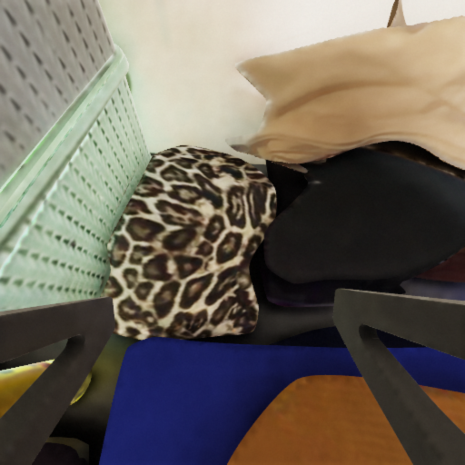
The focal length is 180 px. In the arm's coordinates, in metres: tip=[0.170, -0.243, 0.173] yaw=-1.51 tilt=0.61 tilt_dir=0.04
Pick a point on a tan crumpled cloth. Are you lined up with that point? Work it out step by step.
Tan crumpled cloth: pixel (325, 80)
Where the gripper would land if lowered straight down: (227, 316)
Offset right in the image ≈ 0.078 m
Offset up in the image ≈ 0.170 m
Image right, in the arm's axes = (cos(yaw), sin(yaw)) = (cos(-1.51), sin(-1.51)) = (0.061, -0.998)
Image up, in the arm's axes = (-sin(yaw), cos(yaw)) = (0.998, 0.061)
Move = offset right · image right + offset up · image up = 0.078 · (0.061, -0.998) + 0.170 · (0.998, 0.061) = (0.174, -0.067) m
New position = tip + move = (0.170, -0.243) + (0.174, -0.067) = (0.344, -0.310) m
Distance to move = √(0.174² + (-0.067)²) = 0.186 m
Lined up (within 0.02 m)? 0.186 ≥ 0.02, so no
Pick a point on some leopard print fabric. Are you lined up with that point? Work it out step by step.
Leopard print fabric: pixel (153, 282)
Where the gripper would land if lowered straight down: (227, 316)
Offset right in the image ≈ -0.066 m
Offset up in the image ≈ 0.027 m
Image right, in the arm's axes = (cos(yaw), sin(yaw)) = (cos(-1.51), sin(-1.51)) = (0.061, -0.998)
Image up, in the arm's axes = (-sin(yaw), cos(yaw)) = (0.998, 0.061)
Move = offset right · image right + offset up · image up = -0.066 · (0.061, -0.998) + 0.027 · (0.998, 0.061) = (0.023, 0.068) m
New position = tip + move = (0.170, -0.243) + (0.023, 0.068) = (0.193, -0.175) m
Distance to move = √(0.023² + 0.068²) = 0.072 m
Lined up (within 0.02 m)? 0.072 ≥ 0.02, so no
